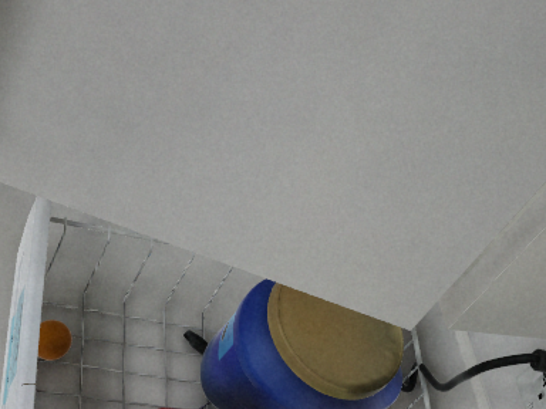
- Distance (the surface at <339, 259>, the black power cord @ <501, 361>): 40.2 cm
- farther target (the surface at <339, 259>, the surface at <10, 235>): the surface at <10, 235>
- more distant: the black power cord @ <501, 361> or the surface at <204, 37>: the black power cord @ <501, 361>
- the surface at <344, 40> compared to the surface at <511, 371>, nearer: the surface at <344, 40>
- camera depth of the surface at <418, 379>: 113.5 cm
